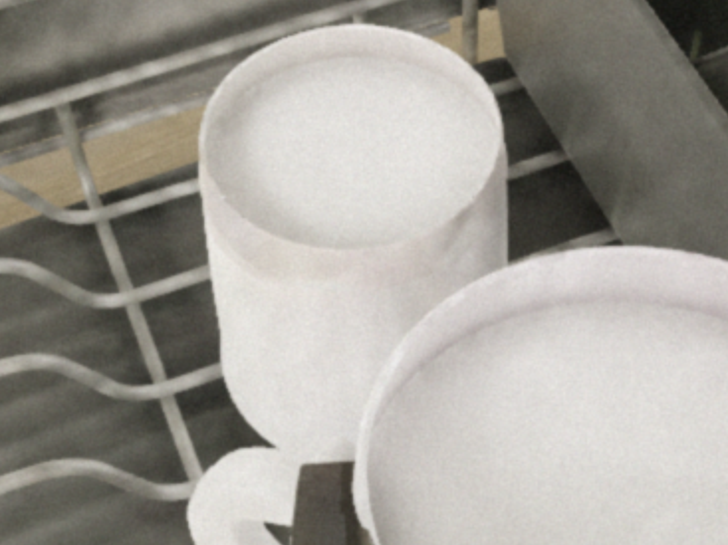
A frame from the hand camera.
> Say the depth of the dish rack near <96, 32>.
38.2 centimeters
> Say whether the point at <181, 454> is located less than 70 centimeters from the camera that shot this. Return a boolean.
true
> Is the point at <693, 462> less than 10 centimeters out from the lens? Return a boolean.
false
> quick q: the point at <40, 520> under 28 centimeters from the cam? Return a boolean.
false
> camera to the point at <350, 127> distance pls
32.0 centimeters
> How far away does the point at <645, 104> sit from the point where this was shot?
31.8 centimeters
